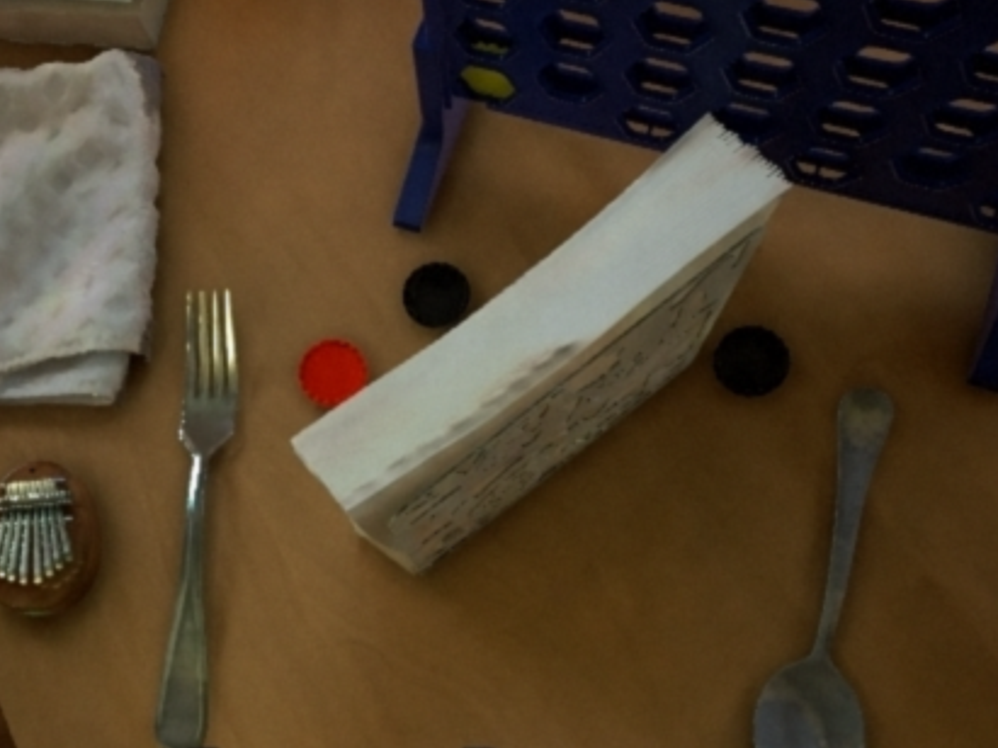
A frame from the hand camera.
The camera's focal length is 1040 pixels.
How wide is the black token seen at (450,290), so I know how far to open the claw in inches? Tell me briefly.
Answer:
Looks like 1.2 in.
What depth would a depth sensor at the camera report for the white rectangular block seen at (722,278) in inches? Tell me briefly.
Answer:
Roughly 13.7 in.
How far off is the silver fork seen at (185,664) from whoever took this picture in inches? Answer in a sentence.
Answer:
It's roughly 18.1 in from the lens.
